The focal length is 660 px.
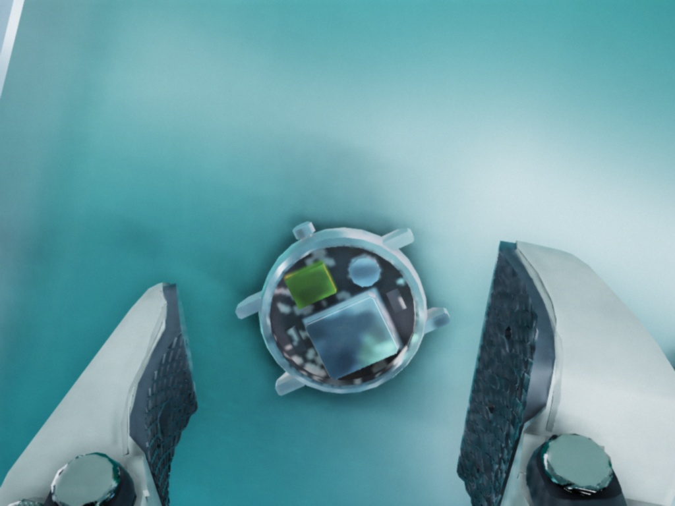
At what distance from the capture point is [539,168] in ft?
0.481

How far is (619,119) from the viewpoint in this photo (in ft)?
0.473

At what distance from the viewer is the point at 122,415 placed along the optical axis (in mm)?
97

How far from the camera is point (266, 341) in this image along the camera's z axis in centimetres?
14.5

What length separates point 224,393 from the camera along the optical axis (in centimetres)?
15.9

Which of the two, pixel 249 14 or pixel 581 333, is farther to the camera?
pixel 249 14

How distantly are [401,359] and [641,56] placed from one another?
0.083 meters

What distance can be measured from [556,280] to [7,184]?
0.121 m

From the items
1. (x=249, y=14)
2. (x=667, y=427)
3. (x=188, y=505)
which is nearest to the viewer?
(x=667, y=427)

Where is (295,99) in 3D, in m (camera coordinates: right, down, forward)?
(-0.009, -0.034, 0.144)

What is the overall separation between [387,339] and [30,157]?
0.089 metres

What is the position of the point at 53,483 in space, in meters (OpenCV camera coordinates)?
(-0.034, 0.028, 0.079)

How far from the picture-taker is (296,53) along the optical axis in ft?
0.466

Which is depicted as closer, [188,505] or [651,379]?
[651,379]

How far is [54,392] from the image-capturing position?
16.0cm

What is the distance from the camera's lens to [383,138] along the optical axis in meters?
0.146

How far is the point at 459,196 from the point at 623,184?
36 mm
